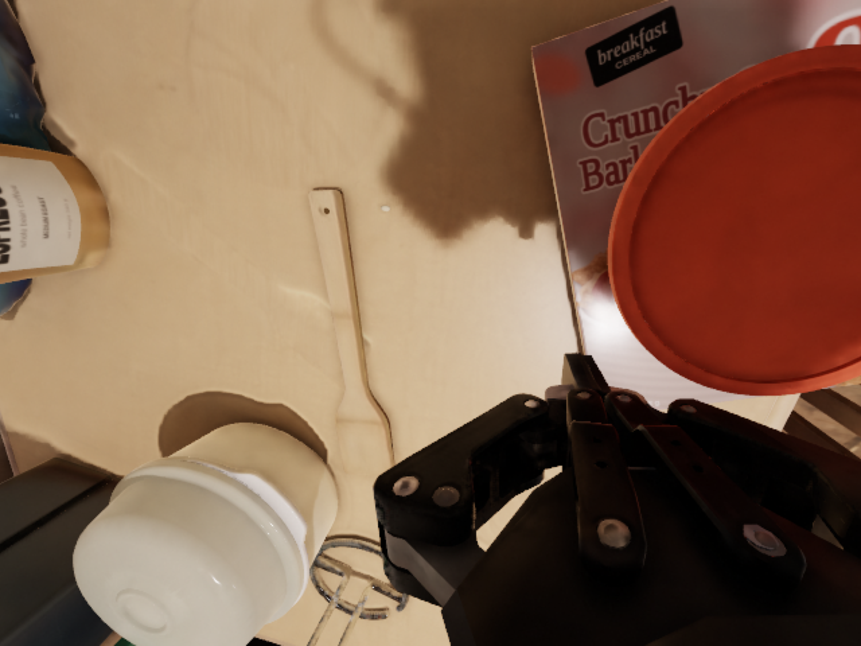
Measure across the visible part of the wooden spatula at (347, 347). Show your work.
True size: about 29.7 cm
Endpoints: (317, 191), (372, 476)
Size in pixels = sqrt((372 - 317)^2 + (476 - 191)^2) = 290 px
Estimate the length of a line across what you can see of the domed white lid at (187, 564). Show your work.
True size: about 16.9 cm
Endpoints: (108, 506), (268, 623)
Size in pixels = sqrt((268 - 108)^2 + (623 - 506)^2) = 198 px
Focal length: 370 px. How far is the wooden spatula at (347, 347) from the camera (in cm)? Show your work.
Distance from the camera = focal length * true size / size in pixels = 370 * 29.7 / 290 = 37.9 cm
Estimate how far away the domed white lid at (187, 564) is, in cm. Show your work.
Distance from the camera = focal length * true size / size in pixels = 370 * 16.9 / 198 = 31.6 cm
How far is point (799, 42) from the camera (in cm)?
20.9
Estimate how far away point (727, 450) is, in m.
0.110
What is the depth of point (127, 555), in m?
0.296
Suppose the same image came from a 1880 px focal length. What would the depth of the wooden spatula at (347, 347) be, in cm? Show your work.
Distance from the camera = focal length * true size / size in pixels = 1880 * 29.7 / 290 = 192.5 cm
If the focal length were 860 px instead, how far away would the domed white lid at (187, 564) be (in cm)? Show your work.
Distance from the camera = focal length * true size / size in pixels = 860 * 16.9 / 198 = 73.4 cm
